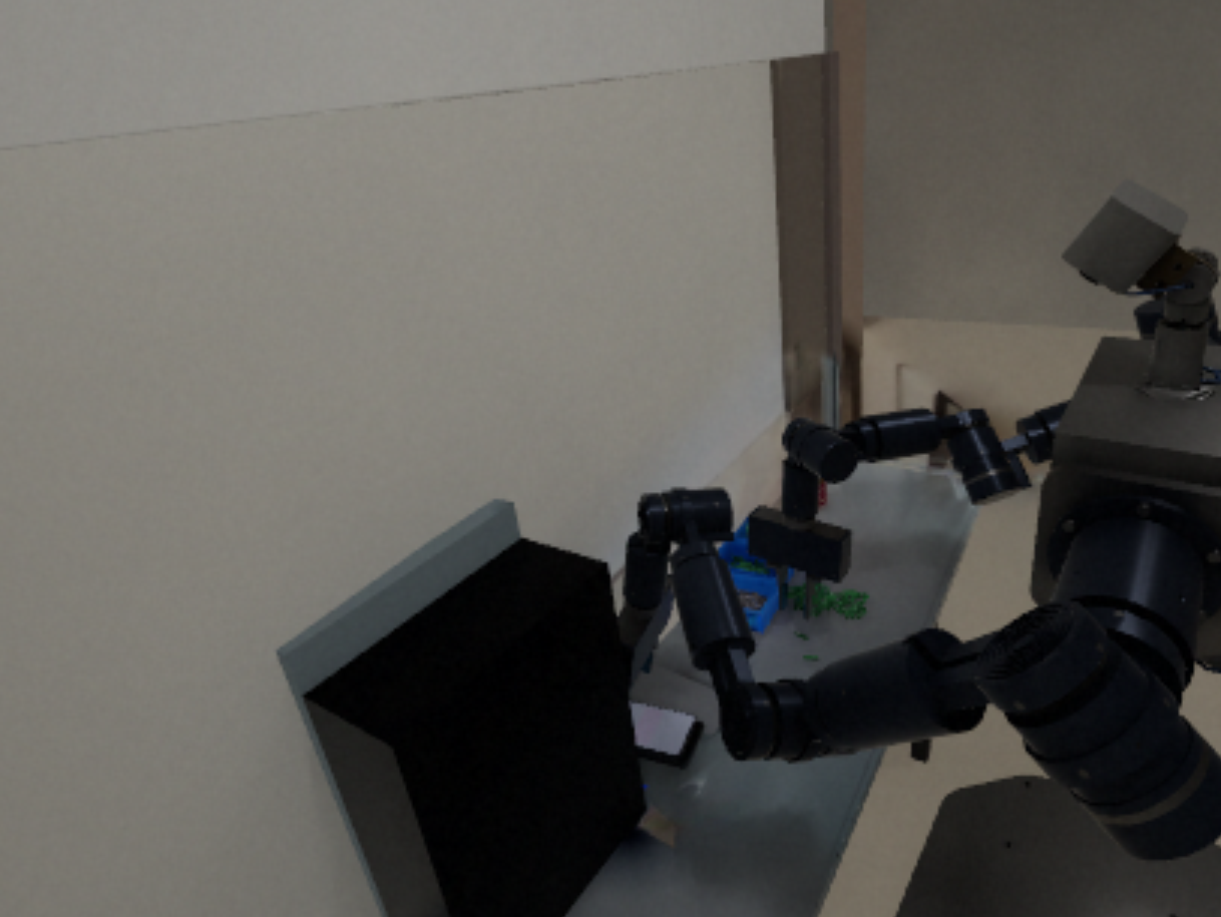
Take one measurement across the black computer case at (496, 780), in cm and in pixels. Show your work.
Real size ≈ 33.6 cm
Edge pixels: (355, 835), (634, 727)
Apparent size = sqrt((634 - 355)^2 + (835 - 727)^2) = 299 px
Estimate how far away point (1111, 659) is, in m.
0.516
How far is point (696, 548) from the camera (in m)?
0.885
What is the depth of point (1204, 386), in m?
0.754
